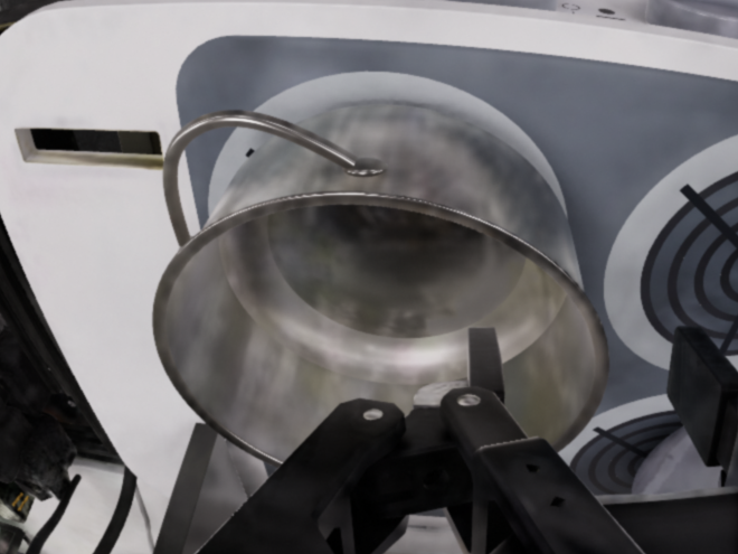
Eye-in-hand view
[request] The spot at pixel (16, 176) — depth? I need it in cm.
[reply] 20.7 centimetres.
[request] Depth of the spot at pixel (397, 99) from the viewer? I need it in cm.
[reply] 16.7 centimetres.
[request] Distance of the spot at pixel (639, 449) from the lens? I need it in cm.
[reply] 26.7 centimetres.
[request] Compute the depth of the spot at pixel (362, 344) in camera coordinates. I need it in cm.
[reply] 23.5 centimetres.
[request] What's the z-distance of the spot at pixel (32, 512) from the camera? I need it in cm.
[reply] 56.8 centimetres.
